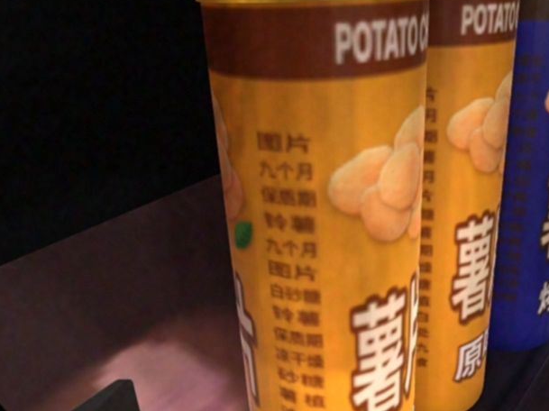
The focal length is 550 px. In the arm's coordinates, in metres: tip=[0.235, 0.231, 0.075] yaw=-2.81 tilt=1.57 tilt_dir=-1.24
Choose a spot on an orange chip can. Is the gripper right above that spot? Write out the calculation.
Orange chip can: at (330, 143)
Spot straight below the gripper: below the picture
Error right in the picture ≈ -0.005 m
Error up in the picture ≈ 0.059 m
Picture right, in the arm's axes = (cos(yaw), sin(yaw)) = (cos(-2.81), sin(-2.81)) = (-0.946, -0.326)
Picture up, in the arm's axes = (-sin(yaw), cos(yaw)) = (0.326, -0.946)
Move = error right × picture right + error up × picture up = -0.005 × (-0.946, -0.326) + 0.059 × (0.326, -0.946) = (0.024, -0.054) m
New position = tip + move = (0.235, 0.231) + (0.024, -0.054) = (0.259, 0.177) m
Length of the move = √(0.024² + (-0.054)²) = 0.059 m
Lined up (within 0.02 m)? 0.059 ≥ 0.02, so no
